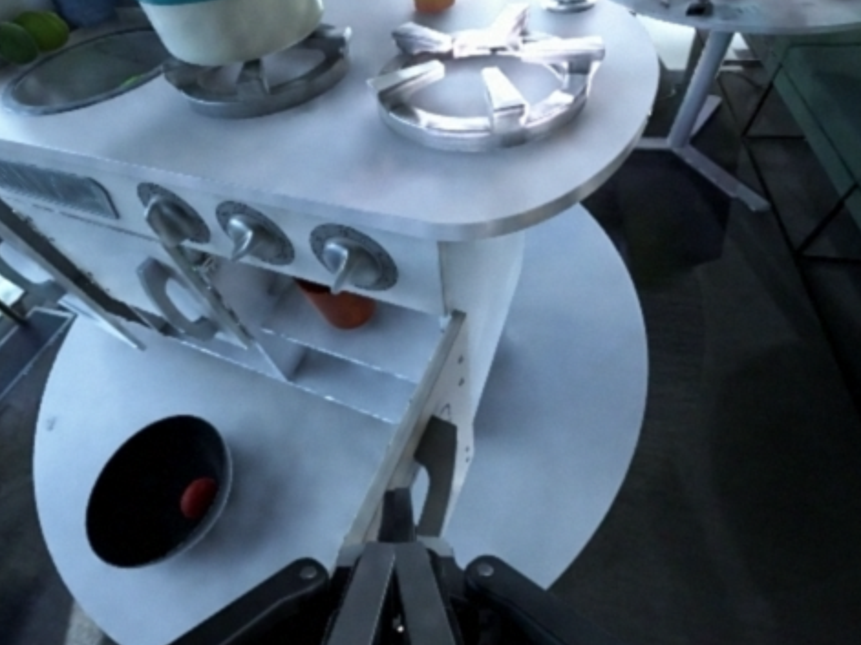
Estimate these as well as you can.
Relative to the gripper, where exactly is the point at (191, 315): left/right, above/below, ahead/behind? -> 24.2 centimetres left, 3.3 centimetres up, 31.5 centimetres forward.
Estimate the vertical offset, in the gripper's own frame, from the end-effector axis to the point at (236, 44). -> 23.7 centimetres up.
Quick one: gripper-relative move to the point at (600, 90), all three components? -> 12.0 centimetres right, 20.2 centimetres up, 9.1 centimetres forward.
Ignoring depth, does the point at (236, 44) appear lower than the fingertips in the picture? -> No.
